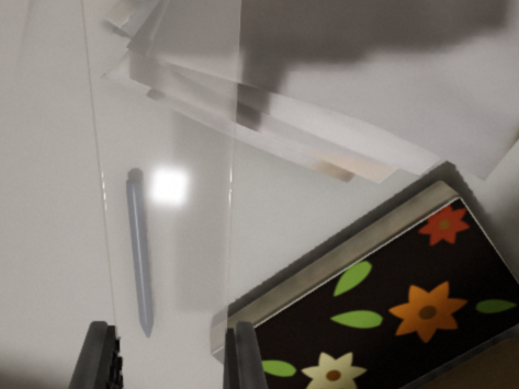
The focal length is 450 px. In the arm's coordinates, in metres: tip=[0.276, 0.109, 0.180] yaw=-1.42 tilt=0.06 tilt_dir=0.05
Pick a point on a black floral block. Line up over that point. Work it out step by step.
Black floral block: pixel (459, 287)
Spot straight below the gripper: (181, 166)
Error right in the picture ≈ 0.140 m
Error up in the picture ≈ -0.059 m
Picture right, in the arm's axes = (cos(yaw), sin(yaw)) = (cos(-1.42), sin(-1.42)) = (0.150, -0.989)
Picture up, in the arm's axes = (-sin(yaw), cos(yaw)) = (0.989, 0.150)
Move = error right * picture right + error up * picture up = 0.140 * (0.150, -0.989) + (-0.059) * (0.989, 0.150) = (-0.037, -0.147) m
New position = tip + move = (0.276, 0.109) + (-0.037, -0.147) = (0.239, -0.038) m
Distance to move = sqrt((-0.037)^2 + (-0.147)^2) = 0.152 m
Lined up before the move (within 0.02 m)? 0.152 >= 0.02, so no
